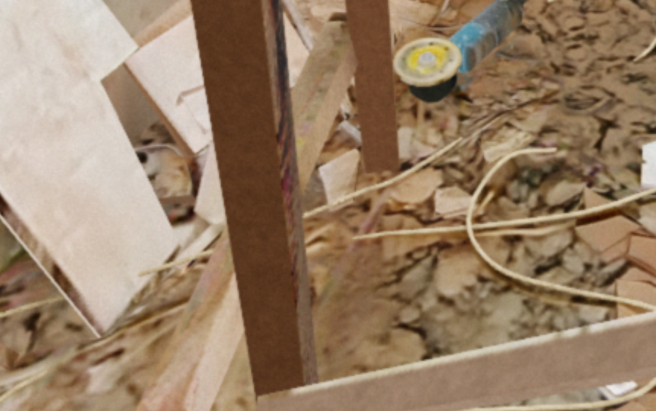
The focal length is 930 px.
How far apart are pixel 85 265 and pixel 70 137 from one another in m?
0.15

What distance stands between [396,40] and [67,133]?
1.744 ft

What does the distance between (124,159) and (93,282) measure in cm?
15.9

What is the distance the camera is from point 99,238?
46.69 inches

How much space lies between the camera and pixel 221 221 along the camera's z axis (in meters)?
1.26

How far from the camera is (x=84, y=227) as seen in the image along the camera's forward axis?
117.3 cm

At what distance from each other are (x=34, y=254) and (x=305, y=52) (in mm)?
523

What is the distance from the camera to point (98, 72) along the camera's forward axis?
1.19 metres

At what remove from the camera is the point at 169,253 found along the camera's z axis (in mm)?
1251

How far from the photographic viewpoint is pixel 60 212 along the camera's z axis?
1153 millimetres

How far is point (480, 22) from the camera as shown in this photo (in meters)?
1.41

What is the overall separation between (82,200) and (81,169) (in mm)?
37

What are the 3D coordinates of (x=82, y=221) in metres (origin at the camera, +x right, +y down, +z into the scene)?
(-0.293, 0.021, 1.172)

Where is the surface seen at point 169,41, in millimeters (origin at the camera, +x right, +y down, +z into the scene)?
(-217, -227, 1342)

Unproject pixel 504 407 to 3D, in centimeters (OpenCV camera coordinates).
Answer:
(19.2, 22.0, 98.8)

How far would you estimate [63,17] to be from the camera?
1.16m

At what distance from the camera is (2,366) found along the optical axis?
1169mm

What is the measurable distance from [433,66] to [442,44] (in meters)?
0.05
